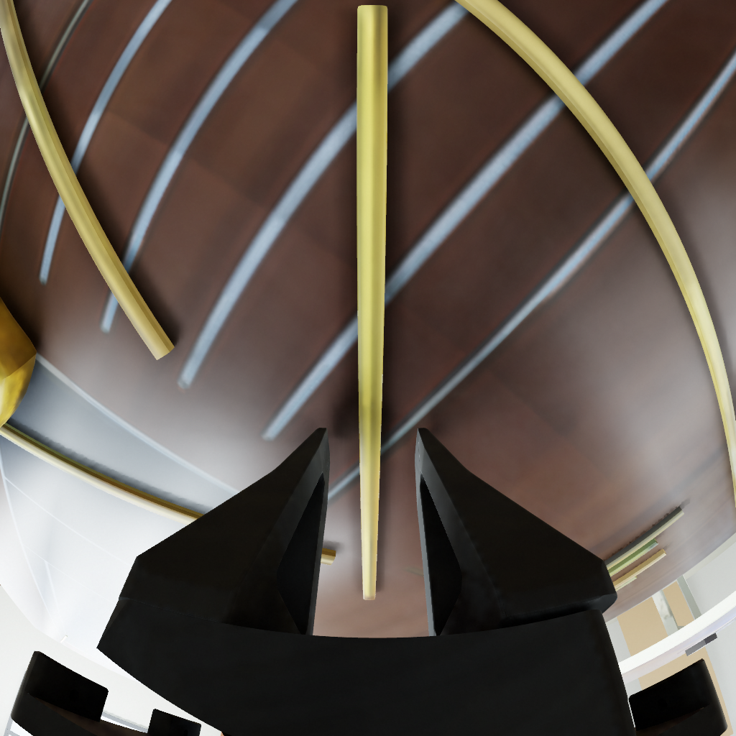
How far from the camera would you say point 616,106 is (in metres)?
0.064

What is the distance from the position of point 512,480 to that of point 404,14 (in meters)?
0.156

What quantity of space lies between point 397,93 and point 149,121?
66mm

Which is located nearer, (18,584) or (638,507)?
(638,507)

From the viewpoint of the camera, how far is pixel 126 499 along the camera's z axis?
13.9 centimetres

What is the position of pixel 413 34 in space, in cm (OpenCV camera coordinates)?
(1.1, -7.9, 6.0)

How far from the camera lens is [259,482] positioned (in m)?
0.073

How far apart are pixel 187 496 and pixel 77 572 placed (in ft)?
0.781

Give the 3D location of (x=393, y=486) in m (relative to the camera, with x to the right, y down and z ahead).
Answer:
(0.010, 0.045, 0.132)

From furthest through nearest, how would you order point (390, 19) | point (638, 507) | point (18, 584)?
point (18, 584), point (638, 507), point (390, 19)

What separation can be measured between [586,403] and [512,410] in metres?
0.029

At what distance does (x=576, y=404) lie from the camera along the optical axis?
4.43 inches

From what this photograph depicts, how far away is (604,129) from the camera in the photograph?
0.211ft

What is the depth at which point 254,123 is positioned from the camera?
7.2 cm

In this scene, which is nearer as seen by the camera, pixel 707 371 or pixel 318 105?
pixel 318 105

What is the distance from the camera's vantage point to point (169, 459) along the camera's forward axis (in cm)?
12.9

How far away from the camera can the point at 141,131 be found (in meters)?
0.070
